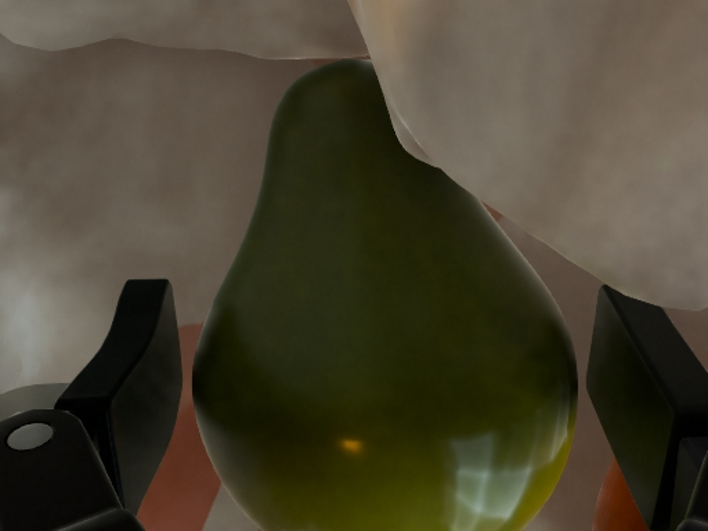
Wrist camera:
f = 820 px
Looking from the camera, how much further away is point 682,318 than point 508,286?
41mm
What's the depth to point 187,20?
135mm
I need the actual distance from point 508,286 to point 624,174, not the on-screen one.
56mm
what depth is point 697,271 at
75mm
What is the direct line distance between point 187,20 and point 682,318?
110mm
I need to know which of point 624,174 and point 268,466 is farther from the camera.
point 268,466
does point 628,422 sit further than 85mm away from the lens
Write 1 for yes and 0 for no.
1
